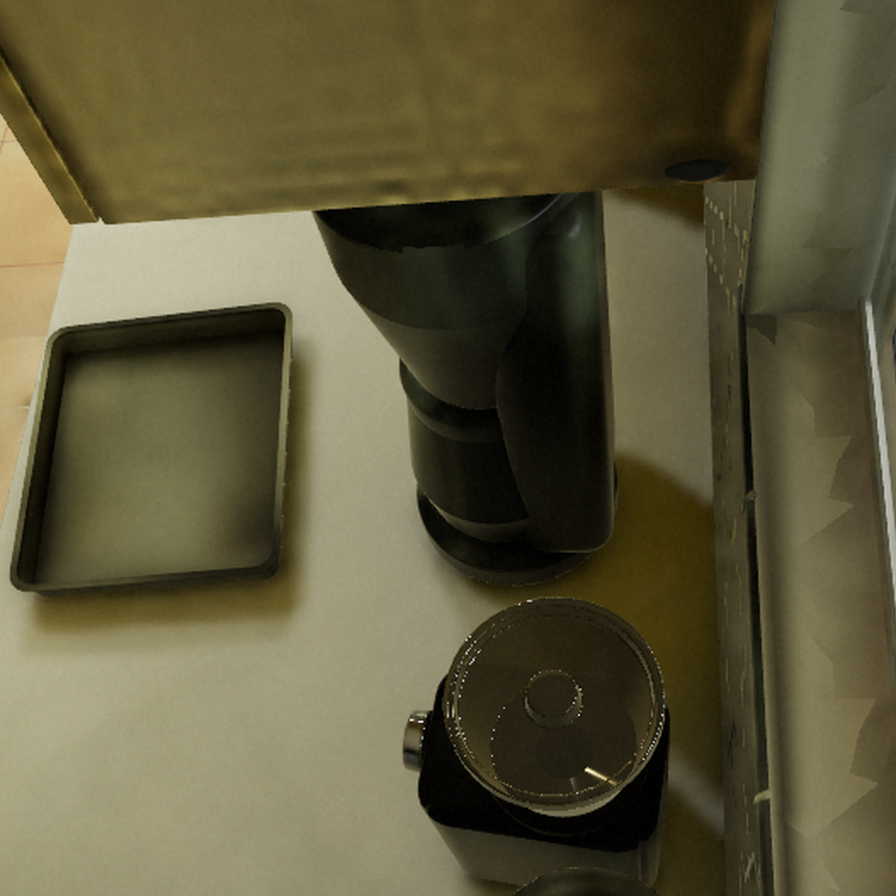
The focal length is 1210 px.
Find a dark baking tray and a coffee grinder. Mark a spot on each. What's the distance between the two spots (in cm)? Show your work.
Dark baking tray: at (201, 504), depth ≈ 109.3 cm
Coffee grinder: at (505, 779), depth ≈ 66.8 cm
Offset in the image plane ≈ 30.4 cm
Depth offset = 109.3 − 66.8 = 42.5 cm
Distance = √(offset in the image plane² + depth offset²) = √(30.4² + 42.5²) = 52.3 cm
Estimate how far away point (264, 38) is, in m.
0.536
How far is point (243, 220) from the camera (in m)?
1.231
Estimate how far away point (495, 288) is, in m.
0.667
